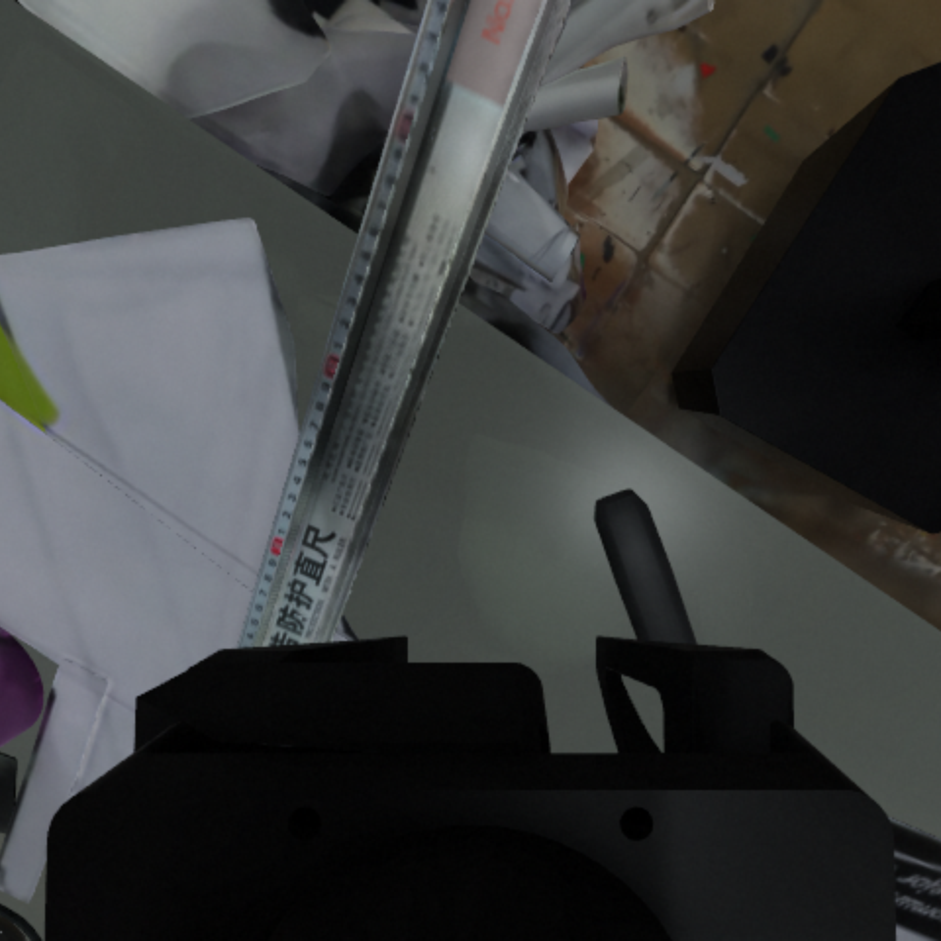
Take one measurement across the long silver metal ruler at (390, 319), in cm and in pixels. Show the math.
True span ≈ 5.0 cm
Endpoints: (339, 300), (444, 339)
Span in the image = √((444 - 339)² + (339 - 300)²) = 112 px
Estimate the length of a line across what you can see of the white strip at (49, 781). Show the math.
True span ≈ 3.3 cm
Endpoints: (25, 774), (72, 789)
Span in the image = √((72 - 25)² + (789 - 774)²) = 49 px
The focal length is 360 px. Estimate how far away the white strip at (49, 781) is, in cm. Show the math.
Distance from the camera = focal length · true span / span in the image = 360 · 3.3 / 49 = 24.2 cm
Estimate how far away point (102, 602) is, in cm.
21.1
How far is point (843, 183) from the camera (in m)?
0.58
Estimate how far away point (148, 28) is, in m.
0.24
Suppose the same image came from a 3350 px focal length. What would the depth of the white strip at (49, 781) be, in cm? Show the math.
Distance from the camera = focal length · true span / span in the image = 3350 · 3.3 / 49 = 225.6 cm
